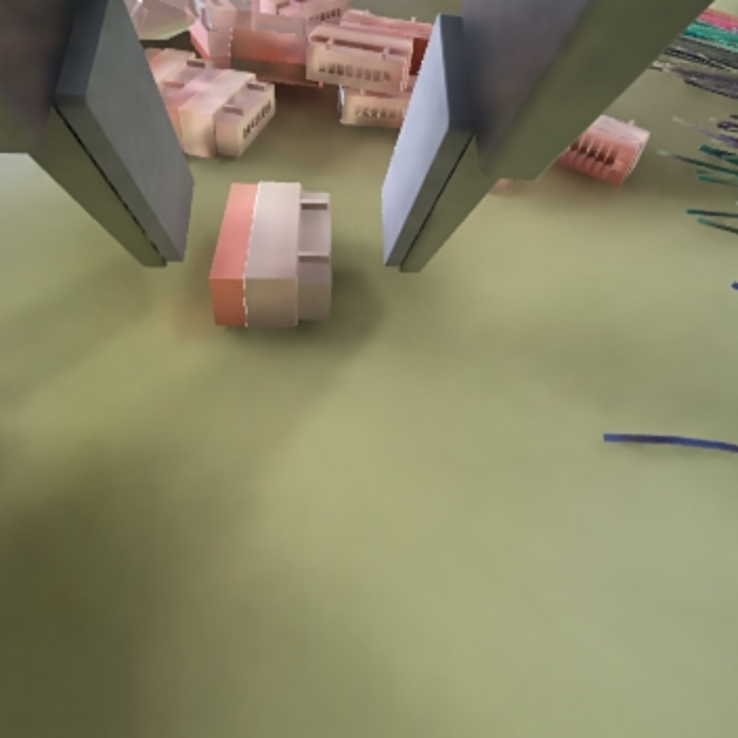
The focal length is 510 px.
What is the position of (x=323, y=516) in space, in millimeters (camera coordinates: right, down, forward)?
(-6, 17, 82)

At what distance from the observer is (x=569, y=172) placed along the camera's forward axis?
0.145 metres

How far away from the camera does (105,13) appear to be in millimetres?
47

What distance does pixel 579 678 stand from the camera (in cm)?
7.4

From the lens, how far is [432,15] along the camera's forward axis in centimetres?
23.0

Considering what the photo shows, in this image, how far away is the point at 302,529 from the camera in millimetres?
80

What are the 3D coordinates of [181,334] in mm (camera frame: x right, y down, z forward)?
(-35, -10, 97)

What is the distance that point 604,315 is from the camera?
0.110 m

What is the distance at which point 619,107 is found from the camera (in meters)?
0.179

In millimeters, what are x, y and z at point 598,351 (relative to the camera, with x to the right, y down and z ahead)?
(47, -7, 104)

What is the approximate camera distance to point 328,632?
0.074 meters

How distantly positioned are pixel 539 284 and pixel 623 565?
0.057 metres

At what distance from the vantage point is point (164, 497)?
0.266 feet
